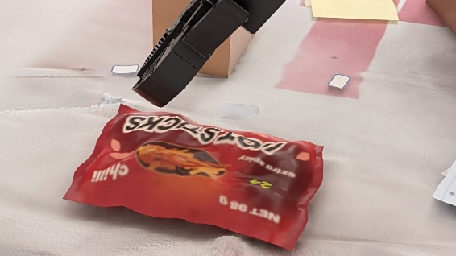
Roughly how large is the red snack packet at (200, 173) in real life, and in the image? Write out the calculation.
True size ~ 20.3 cm
Opposite edges: (94, 149), (311, 198)
Apparent size = sqrt((311 - 94)**2 + (198 - 149)**2) = 222 px
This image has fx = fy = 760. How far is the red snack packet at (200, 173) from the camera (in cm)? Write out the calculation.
Depth = focal length * true size / apparent size = 760 * 20.3 / 222 = 69.5 cm
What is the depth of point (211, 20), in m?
0.551
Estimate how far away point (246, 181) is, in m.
0.640
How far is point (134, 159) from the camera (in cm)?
65.0
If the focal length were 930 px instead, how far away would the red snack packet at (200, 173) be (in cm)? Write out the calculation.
Depth = focal length * true size / apparent size = 930 * 20.3 / 222 = 85.0 cm
